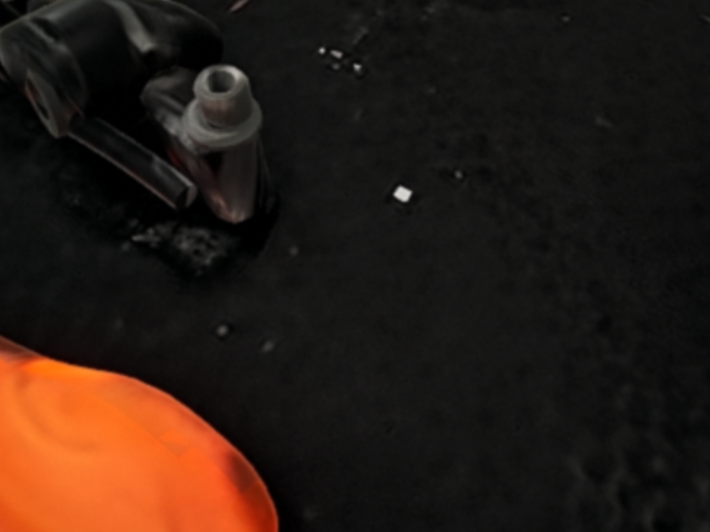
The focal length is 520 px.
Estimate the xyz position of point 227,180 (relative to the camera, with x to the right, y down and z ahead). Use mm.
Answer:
(-24, -16, 102)

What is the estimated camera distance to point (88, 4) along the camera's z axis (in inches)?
3.93

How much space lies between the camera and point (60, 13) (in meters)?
0.098

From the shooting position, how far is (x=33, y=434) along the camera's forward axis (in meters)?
0.077

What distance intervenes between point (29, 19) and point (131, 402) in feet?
0.235

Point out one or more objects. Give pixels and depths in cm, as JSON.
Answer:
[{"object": "black caliper bracket", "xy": [88, 39], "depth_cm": 9.8}]

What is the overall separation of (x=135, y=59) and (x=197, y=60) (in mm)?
15

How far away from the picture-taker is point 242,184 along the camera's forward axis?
105 mm

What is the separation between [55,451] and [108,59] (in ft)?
0.227

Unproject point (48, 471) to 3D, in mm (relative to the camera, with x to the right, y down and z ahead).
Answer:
(-43, 29, 73)

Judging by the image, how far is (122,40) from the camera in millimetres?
100

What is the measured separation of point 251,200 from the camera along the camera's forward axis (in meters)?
0.111

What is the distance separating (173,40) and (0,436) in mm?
78

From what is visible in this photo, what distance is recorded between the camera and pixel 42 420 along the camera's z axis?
0.255ft

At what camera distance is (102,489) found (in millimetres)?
72
